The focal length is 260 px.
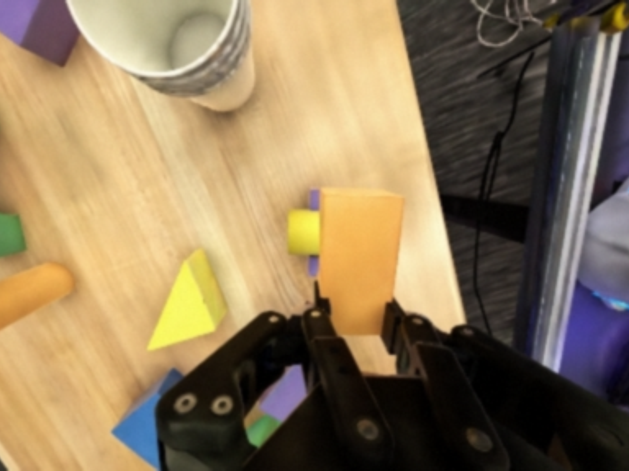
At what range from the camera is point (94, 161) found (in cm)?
23.2

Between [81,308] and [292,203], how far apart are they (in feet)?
0.84

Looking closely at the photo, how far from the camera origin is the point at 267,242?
0.862 ft

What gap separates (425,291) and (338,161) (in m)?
0.16

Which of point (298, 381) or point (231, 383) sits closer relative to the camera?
point (231, 383)

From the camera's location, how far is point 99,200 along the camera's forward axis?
24.0 cm

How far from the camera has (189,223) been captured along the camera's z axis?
25.2 centimetres

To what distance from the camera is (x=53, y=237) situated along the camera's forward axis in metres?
0.24

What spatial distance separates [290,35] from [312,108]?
0.201ft

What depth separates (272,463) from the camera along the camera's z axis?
0.06 meters

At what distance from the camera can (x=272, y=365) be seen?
0.362 ft

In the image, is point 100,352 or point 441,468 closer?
point 441,468

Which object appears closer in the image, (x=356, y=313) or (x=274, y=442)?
(x=274, y=442)

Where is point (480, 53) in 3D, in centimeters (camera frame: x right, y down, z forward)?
(66.8, -75.3, 115.5)

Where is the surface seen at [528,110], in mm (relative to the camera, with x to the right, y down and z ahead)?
(897, -538, 1222)

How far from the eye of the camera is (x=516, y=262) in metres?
1.37

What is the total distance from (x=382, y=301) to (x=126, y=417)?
0.980ft
